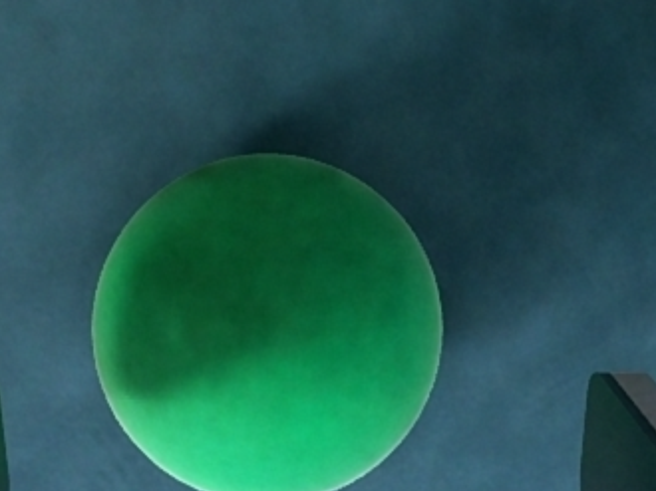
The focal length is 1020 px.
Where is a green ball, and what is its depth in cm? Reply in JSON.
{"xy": [229, 307], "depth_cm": 15.7}
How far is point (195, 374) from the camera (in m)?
0.159
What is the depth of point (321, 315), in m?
0.158
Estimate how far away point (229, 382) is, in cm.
15.8
